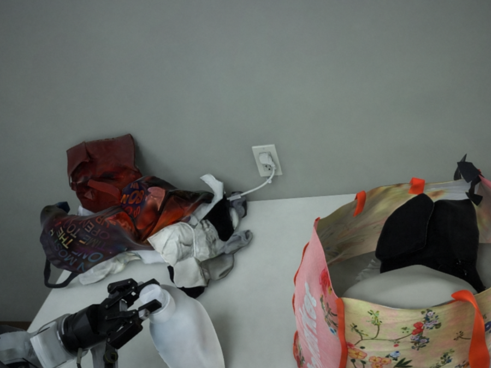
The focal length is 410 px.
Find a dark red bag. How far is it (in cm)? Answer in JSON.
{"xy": [102, 238], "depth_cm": 110.0}
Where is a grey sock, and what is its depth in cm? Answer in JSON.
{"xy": [225, 261], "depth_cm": 115.9}
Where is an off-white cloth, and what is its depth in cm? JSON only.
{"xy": [191, 269], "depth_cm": 109.1}
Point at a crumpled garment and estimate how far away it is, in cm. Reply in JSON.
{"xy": [212, 243], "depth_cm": 116.8}
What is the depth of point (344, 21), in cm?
90.7
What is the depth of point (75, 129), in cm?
123.4
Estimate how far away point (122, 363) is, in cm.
101.7
